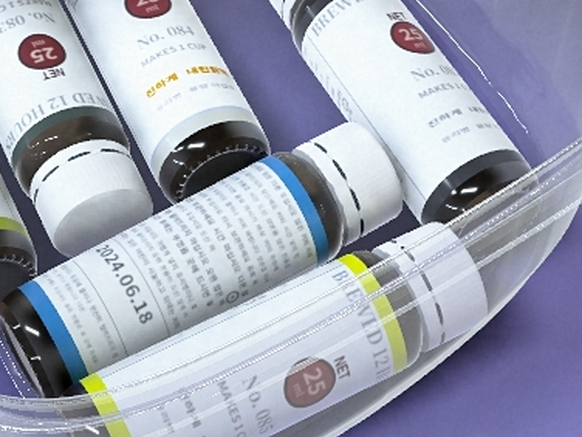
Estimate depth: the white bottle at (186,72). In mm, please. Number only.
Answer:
319
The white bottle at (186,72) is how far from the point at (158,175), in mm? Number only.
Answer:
22
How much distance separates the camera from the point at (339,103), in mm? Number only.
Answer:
328
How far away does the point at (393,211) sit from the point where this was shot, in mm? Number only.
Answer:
313
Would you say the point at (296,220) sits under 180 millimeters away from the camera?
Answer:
No
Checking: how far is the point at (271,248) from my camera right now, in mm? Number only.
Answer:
299
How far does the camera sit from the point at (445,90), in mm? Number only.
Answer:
314
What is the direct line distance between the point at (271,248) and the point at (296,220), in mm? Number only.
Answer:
7
